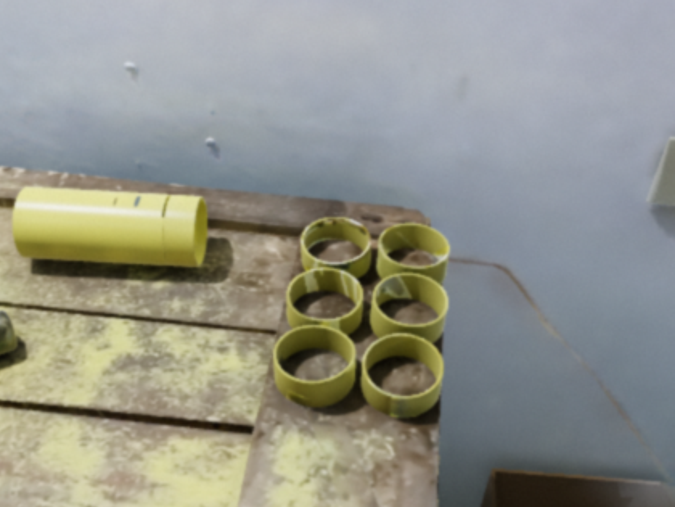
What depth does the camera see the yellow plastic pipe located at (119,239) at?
563 mm

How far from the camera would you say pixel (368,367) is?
511 mm

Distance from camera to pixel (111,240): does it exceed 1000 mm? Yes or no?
no

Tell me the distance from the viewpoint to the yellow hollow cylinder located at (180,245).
563 mm

